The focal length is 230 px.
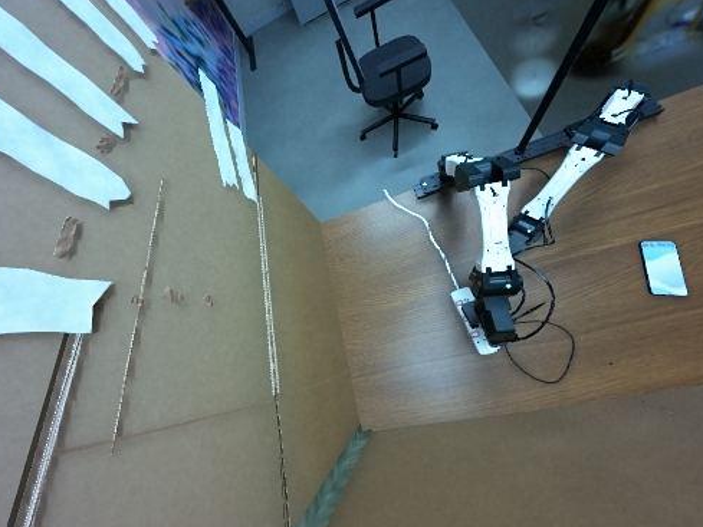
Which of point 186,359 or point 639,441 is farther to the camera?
point 639,441

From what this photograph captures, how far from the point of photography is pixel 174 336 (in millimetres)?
280

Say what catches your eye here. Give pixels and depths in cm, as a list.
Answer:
- phone (657, 253): 65.0 cm

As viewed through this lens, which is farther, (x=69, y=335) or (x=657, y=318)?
(x=657, y=318)

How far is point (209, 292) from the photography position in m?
0.348

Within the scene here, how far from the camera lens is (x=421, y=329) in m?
0.784

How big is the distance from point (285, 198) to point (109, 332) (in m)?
0.575

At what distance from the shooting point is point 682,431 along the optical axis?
0.433 metres

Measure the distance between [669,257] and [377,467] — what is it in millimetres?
981

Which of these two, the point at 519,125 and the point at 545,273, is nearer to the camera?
the point at 545,273

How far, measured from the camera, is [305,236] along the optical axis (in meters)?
0.797

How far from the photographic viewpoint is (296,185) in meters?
2.078

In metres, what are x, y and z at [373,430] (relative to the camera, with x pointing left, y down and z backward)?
(-0.069, 0.547, -0.747)

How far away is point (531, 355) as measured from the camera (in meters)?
0.680

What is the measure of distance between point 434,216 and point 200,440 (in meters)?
0.878

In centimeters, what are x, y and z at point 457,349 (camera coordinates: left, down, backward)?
(-34.4, 27.9, -73.8)

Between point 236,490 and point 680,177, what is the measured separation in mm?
1339

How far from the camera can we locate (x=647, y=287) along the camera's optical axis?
2.108 feet
